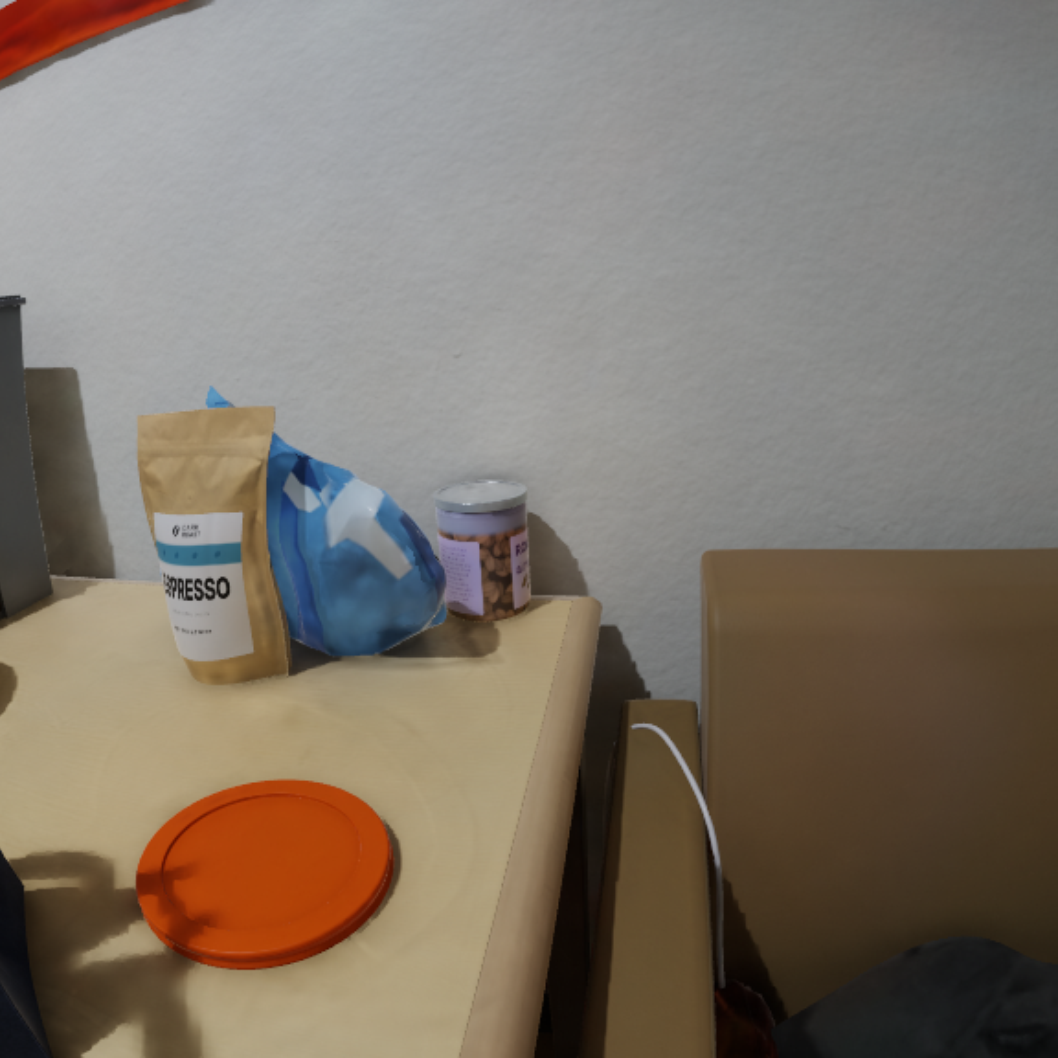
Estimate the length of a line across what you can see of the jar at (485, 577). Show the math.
True size ≈ 10.1 cm
Endpoints: (481, 512), (488, 620)
Size in the image = √((488 - 481)² + (620 - 512)²) = 108 px
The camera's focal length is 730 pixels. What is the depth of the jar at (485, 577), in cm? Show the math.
Depth = focal length · true size / size in the image = 730 · 10.1 / 108 = 68.3 cm
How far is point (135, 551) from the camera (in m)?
0.792
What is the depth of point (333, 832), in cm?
36.7
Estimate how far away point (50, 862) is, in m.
0.323
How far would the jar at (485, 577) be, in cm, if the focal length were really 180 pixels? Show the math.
Depth = focal length · true size / size in the image = 180 · 10.1 / 108 = 16.8 cm
